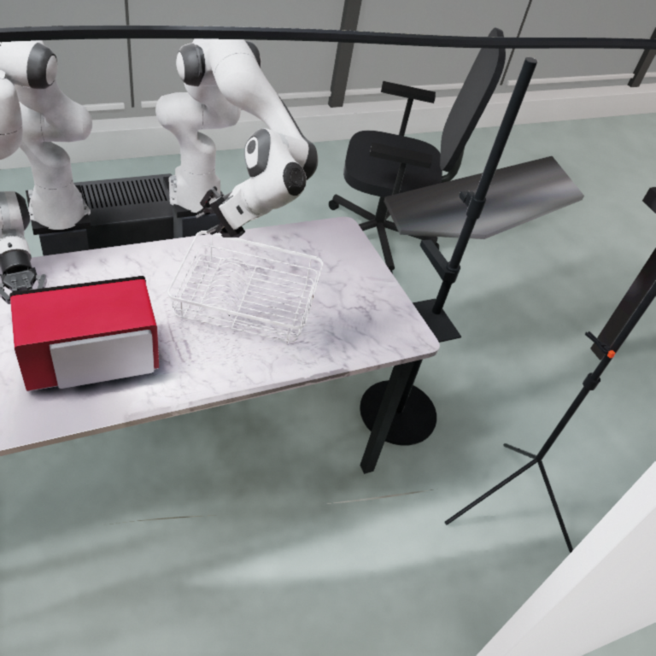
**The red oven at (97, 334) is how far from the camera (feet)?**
5.3 feet

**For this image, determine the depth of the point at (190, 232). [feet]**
7.5 feet

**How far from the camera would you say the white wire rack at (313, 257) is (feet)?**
6.7 feet

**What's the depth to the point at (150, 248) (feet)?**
6.9 feet

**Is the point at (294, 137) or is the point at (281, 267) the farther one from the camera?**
the point at (281, 267)

